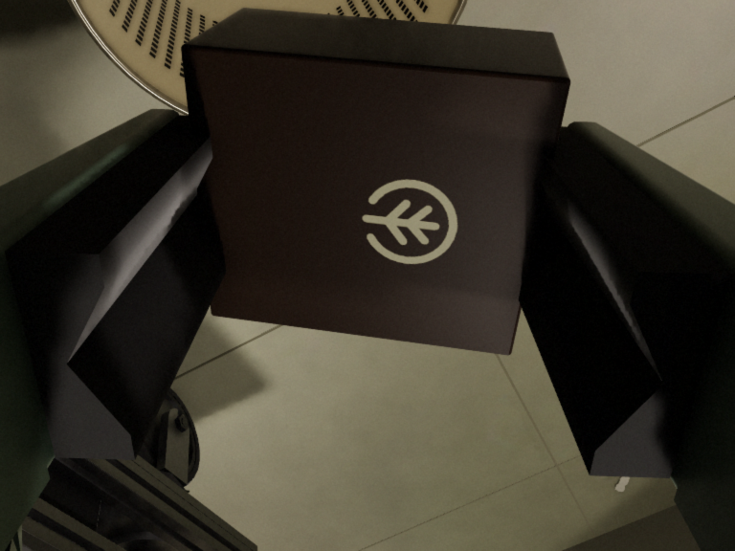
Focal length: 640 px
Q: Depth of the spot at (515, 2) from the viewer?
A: Approximately 64.4 centimeters.
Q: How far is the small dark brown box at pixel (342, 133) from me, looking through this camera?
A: Approximately 8.2 centimeters.
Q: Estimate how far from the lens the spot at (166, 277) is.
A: Approximately 7.7 centimeters.
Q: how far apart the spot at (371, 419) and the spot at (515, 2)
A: Approximately 63.7 centimeters.
